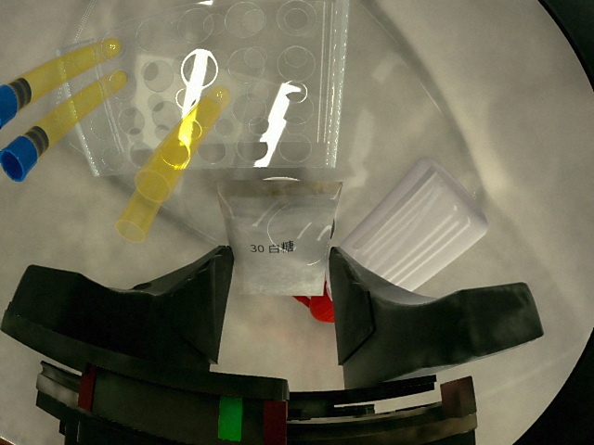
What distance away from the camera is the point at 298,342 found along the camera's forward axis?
0.208m

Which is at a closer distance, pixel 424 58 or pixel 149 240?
pixel 424 58

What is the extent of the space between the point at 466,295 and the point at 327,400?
0.054 metres

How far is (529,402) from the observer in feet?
0.271

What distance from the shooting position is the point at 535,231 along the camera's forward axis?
0.093 m

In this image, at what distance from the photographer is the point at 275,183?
0.121 m

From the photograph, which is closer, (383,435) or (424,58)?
(383,435)

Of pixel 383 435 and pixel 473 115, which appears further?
pixel 473 115

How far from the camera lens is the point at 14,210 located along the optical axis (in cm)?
8.7

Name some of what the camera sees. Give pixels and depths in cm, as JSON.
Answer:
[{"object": "clear plastic rack", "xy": [323, 137], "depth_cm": 10.6}, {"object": "sugar packet", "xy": [268, 260], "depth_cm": 15.2}, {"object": "white wash bottle", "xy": [410, 234], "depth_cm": 12.4}, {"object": "test tube", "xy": [134, 211], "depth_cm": 7.6}]

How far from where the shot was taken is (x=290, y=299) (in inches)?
9.02

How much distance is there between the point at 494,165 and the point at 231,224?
142mm

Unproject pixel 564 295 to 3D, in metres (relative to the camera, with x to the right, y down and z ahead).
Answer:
(0.137, 0.037, 0.081)

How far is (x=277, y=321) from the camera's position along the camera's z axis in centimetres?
20.6

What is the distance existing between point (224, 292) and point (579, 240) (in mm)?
160

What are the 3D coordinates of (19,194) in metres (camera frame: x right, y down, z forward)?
(-0.163, -0.017, 0.093)

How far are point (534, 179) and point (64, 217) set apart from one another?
0.234 m

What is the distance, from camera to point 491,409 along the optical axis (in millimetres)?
99
